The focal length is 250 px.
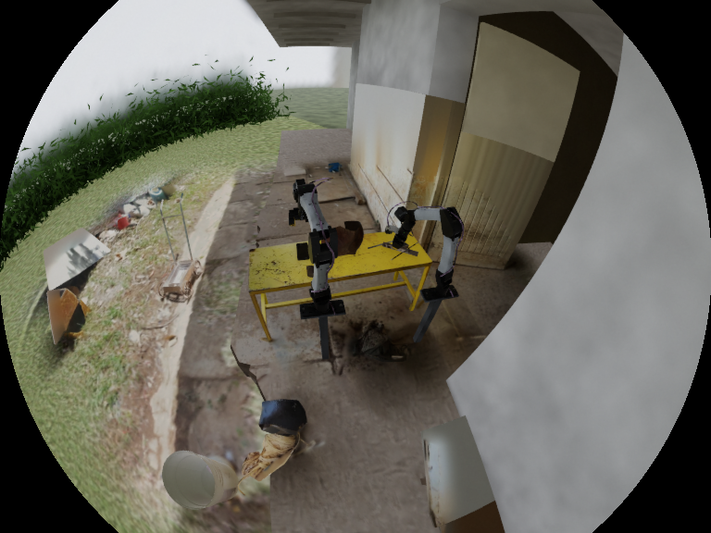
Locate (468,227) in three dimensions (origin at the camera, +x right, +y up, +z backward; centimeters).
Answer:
(95.2, 33.0, -189.5)

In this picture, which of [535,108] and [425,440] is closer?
[425,440]

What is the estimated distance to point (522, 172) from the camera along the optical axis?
4.911 ft

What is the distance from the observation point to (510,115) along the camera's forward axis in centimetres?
122.4

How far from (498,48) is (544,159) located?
3.000ft

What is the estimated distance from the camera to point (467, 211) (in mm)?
1796

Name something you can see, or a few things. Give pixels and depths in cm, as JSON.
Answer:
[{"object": "small wheeled cart", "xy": [183, 284], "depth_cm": 197.4}, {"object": "white plastic bucket", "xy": [187, 474], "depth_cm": 81.9}, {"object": "door", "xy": [504, 183], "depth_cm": 158.8}]

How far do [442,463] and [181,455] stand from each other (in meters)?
1.298

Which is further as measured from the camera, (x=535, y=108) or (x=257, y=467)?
(x=535, y=108)

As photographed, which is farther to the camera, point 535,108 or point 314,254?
point 535,108

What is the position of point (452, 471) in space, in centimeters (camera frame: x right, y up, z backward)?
(39.2, -83.2, -69.6)

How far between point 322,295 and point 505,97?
5.560 feet

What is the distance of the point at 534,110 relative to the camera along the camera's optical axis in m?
1.153

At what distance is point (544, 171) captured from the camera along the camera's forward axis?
4.756 feet

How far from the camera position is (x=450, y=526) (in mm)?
508

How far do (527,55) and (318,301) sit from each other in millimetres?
2012

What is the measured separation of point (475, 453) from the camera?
740 mm

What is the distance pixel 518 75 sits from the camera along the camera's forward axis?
3.322 feet
